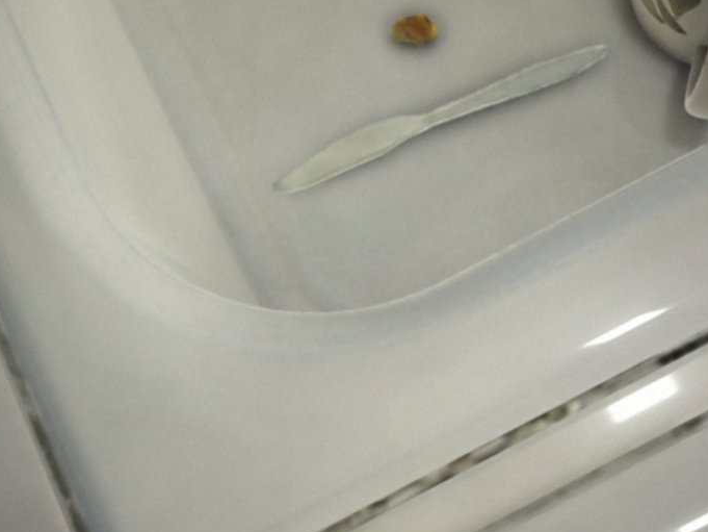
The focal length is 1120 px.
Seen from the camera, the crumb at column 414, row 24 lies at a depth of 50.1 cm.
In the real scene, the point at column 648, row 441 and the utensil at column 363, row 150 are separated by 26.2 cm, point to point.
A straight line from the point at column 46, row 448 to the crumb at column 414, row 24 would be 29.1 cm long.
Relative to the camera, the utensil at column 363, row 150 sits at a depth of 49.6 cm.
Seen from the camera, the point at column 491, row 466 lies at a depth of 26.2 cm.
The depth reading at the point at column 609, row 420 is 26.1 cm.
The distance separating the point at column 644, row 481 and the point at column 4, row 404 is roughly 15.6 cm.
